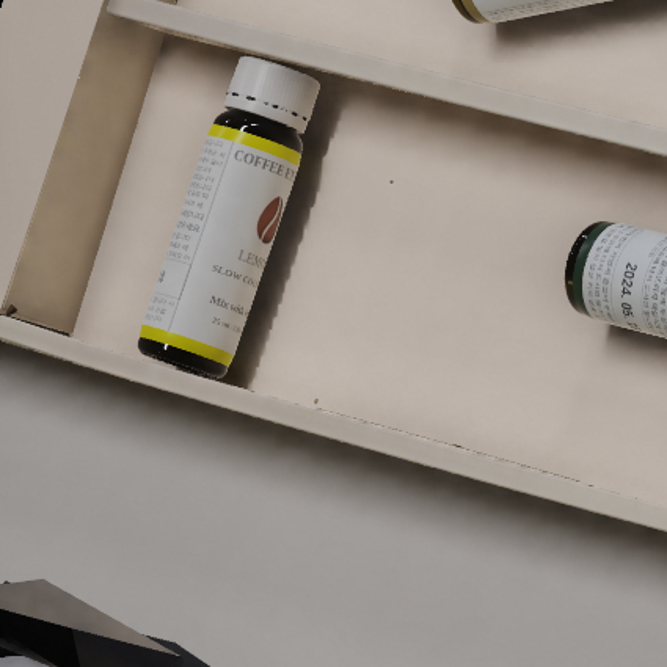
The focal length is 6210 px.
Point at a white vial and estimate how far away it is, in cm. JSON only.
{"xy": [201, 311], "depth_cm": 153.5}
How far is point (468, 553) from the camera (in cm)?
150.7
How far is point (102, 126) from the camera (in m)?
1.578
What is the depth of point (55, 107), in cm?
156.8
